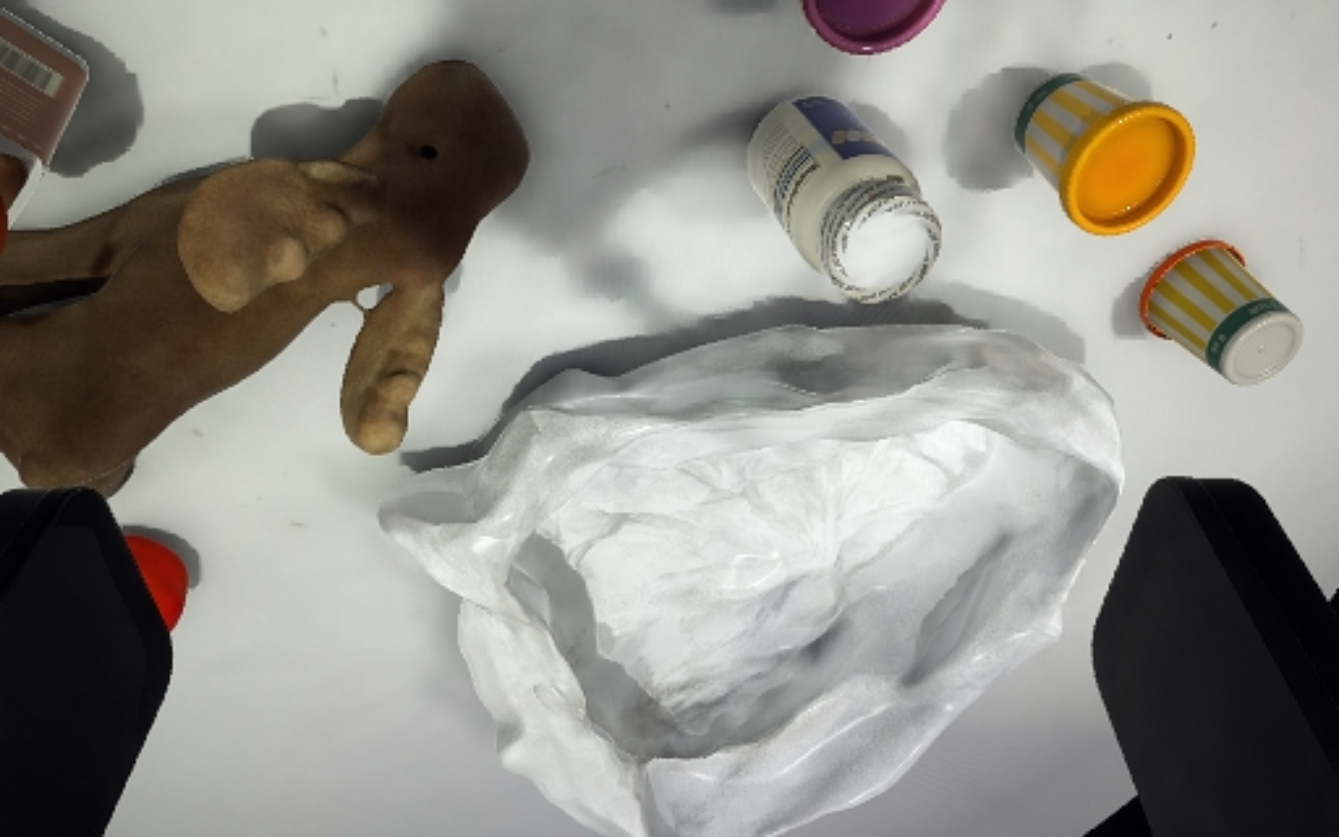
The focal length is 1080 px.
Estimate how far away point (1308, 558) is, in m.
0.680
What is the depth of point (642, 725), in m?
0.562
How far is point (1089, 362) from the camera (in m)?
0.527
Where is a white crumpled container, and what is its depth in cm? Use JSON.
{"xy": [848, 508], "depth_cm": 53.8}
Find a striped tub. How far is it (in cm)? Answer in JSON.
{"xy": [1201, 320], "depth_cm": 47.7}
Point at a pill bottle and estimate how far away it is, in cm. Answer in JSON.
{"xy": [812, 160], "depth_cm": 36.9}
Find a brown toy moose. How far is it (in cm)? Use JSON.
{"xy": [200, 252], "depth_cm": 29.7}
